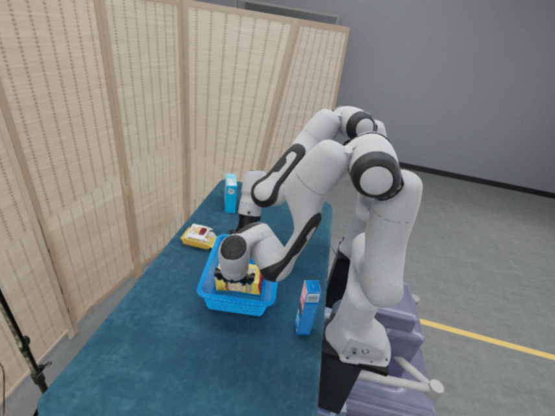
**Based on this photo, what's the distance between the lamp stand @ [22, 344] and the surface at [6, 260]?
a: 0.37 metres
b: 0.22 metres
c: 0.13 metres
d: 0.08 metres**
a

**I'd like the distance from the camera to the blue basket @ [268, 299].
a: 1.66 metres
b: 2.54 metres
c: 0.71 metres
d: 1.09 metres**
d

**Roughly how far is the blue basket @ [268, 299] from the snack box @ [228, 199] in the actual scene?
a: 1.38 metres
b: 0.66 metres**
b

